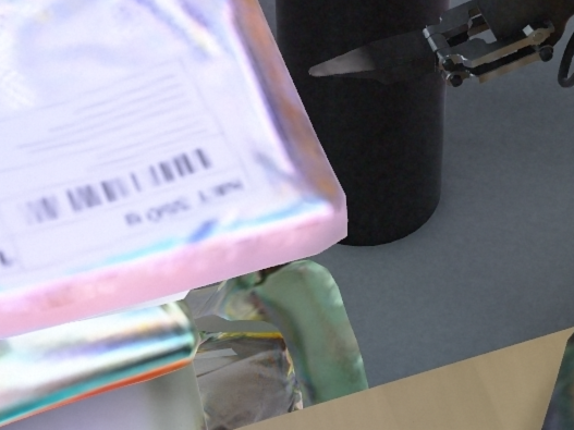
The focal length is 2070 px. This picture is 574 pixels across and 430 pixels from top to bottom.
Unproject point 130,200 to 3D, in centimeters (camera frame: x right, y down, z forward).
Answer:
(-6.7, -0.6, 88.5)

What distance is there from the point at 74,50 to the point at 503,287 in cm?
73.6

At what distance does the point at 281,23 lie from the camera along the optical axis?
1.520m

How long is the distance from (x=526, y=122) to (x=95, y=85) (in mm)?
853

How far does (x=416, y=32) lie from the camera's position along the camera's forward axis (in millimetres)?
1014

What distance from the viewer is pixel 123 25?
0.954 metres

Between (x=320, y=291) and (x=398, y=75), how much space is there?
0.288m

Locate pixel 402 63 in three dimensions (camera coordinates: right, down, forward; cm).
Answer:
(5.6, -7.3, 99.9)

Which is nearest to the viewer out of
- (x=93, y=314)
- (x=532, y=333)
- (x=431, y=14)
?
(x=93, y=314)

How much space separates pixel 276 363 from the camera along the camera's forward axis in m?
1.264

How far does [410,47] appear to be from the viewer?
3.299 feet

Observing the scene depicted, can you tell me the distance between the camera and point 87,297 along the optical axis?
86.3 cm

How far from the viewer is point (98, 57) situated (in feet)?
3.092

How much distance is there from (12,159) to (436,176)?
30.65 inches

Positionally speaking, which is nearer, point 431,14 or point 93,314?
point 93,314

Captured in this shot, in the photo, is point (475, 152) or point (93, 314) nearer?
point (93, 314)

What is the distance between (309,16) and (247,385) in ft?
1.087

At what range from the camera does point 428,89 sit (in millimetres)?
1546

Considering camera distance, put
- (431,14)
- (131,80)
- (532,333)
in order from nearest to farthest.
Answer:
(131,80)
(431,14)
(532,333)

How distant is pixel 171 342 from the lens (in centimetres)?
94.0

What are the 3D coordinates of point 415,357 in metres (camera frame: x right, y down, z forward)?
(0.098, 0.109, 1.577)

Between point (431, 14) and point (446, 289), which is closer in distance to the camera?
point (431, 14)

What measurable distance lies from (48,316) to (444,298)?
783 millimetres
